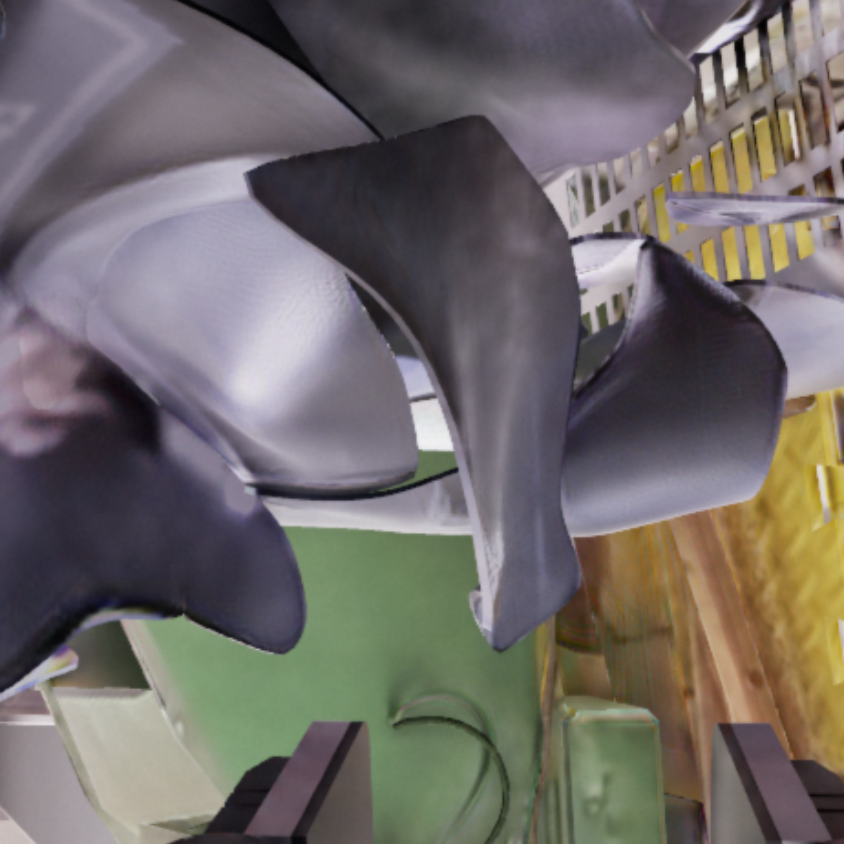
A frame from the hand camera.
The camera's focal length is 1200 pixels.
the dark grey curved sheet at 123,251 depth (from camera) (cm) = 25.2
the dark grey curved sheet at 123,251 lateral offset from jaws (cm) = left 8.9
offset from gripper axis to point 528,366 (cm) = left 0.4, then up 4.9
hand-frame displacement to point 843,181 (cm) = right 9.8, then up 10.1, then forward 28.3
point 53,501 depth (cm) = 27.4
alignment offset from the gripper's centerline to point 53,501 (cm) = left 11.2, then up 1.8
